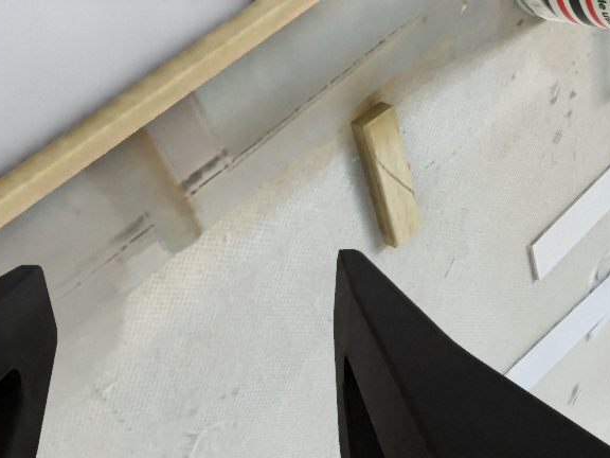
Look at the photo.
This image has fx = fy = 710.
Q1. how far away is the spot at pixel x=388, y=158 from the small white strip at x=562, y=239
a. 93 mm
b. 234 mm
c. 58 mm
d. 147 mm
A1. d

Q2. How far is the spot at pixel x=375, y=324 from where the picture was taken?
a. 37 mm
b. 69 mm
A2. b

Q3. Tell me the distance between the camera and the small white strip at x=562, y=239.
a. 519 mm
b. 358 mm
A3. b

